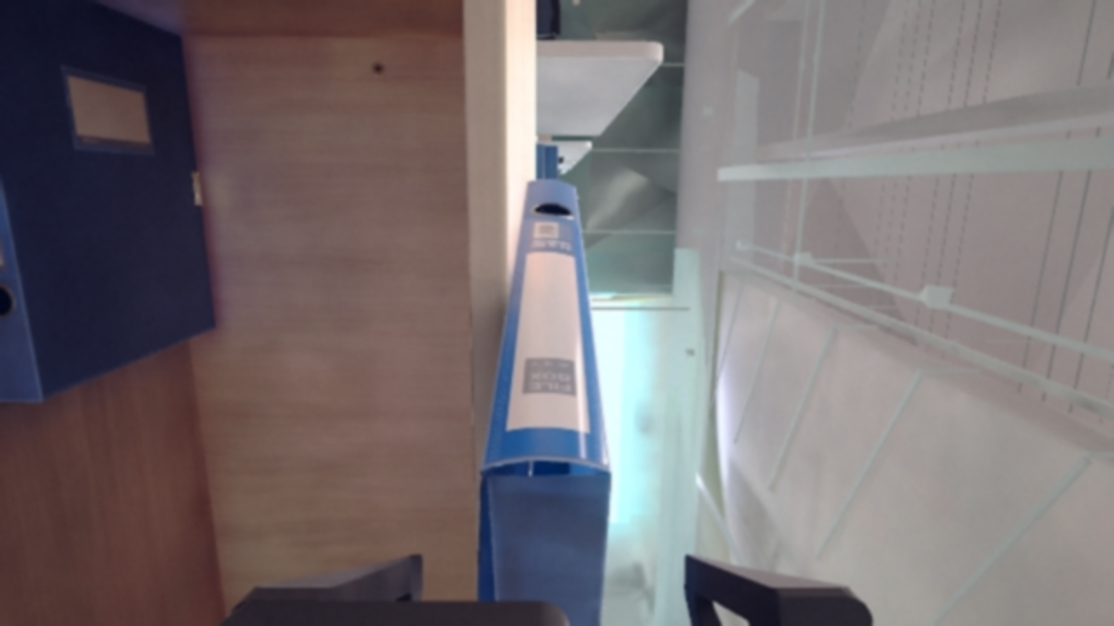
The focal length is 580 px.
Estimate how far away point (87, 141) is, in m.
0.480
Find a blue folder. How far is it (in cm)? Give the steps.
Location: (564, 564)
Opposite edges: (492, 397), (603, 405)
Apparent span = sqrt((603 - 492)^2 + (405 - 397)^2) = 111 px
Real span ≈ 3.7 cm
Distance = focal length * real span / apparent span = 580 * 3.7 / 111 = 19.3 cm
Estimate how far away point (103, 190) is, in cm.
49.7
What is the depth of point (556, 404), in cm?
18.5
